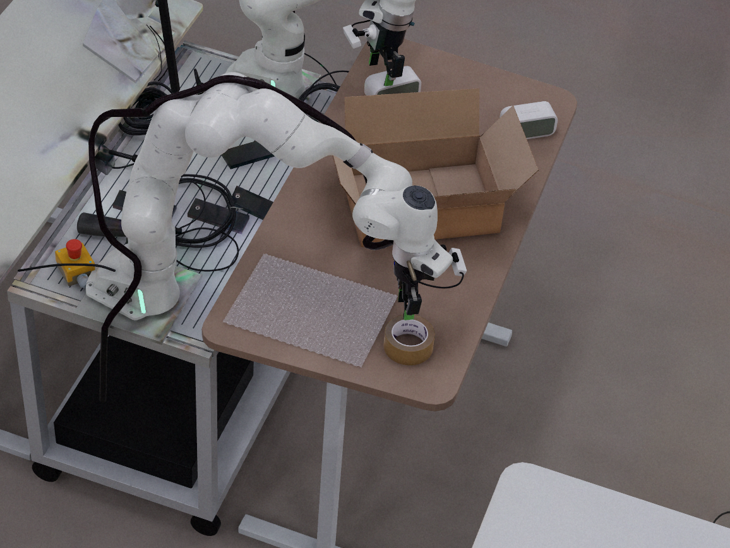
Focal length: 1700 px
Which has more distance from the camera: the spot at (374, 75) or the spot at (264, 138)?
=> The spot at (374, 75) lies farther out.
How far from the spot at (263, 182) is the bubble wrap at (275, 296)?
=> Just about 0.55m.
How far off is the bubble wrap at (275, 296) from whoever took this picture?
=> About 3.95m from the camera.
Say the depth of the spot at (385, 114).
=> I'd estimate 4.15m.
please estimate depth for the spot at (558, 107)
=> 4.48m from the camera.
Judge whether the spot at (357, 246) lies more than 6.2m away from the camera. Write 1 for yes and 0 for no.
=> 0
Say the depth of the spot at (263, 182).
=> 4.41m, roughly.
